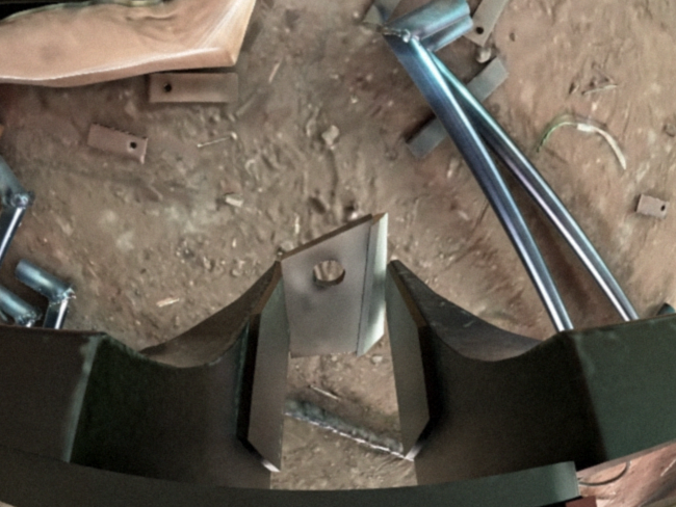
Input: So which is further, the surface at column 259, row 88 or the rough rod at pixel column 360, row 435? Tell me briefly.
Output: The rough rod at pixel column 360, row 435 is farther.
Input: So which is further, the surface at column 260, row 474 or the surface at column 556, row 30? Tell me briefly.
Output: The surface at column 556, row 30 is farther.
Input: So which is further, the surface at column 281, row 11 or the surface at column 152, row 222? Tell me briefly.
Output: The surface at column 152, row 222 is farther.
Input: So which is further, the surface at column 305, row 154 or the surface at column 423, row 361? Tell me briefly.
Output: The surface at column 305, row 154 is farther.
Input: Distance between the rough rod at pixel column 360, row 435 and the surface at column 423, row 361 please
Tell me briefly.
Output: Roughly 36.6cm in a straight line.
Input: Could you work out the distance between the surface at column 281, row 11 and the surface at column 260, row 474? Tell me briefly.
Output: About 26.7cm.
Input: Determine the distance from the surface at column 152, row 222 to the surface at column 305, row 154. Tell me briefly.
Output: Looks like 13.0cm.
